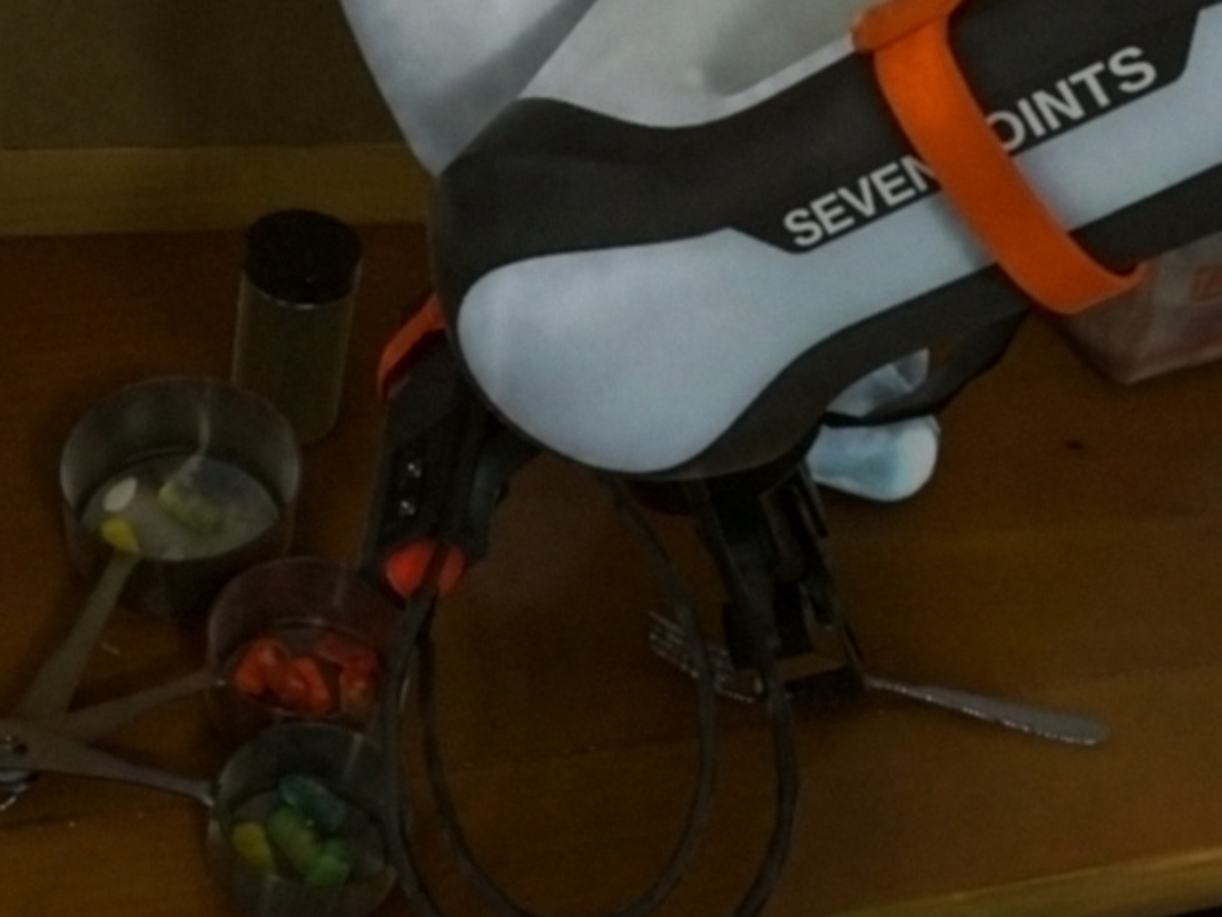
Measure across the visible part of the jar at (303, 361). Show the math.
Physical span ≈ 4.2 cm
Edges: (235, 353), (343, 367)
Span in the image = √((343 − 235)² + (367 − 353)²) = 109 px
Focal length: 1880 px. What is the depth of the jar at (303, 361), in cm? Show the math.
Distance from the camera = focal length × physical span / span in the image = 1880 × 4.2 / 109 = 72.4 cm
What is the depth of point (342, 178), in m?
0.845
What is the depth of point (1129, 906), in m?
0.676
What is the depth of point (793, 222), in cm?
36.1
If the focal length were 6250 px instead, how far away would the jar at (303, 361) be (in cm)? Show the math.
Distance from the camera = focal length × physical span / span in the image = 6250 × 4.2 / 109 = 240.8 cm
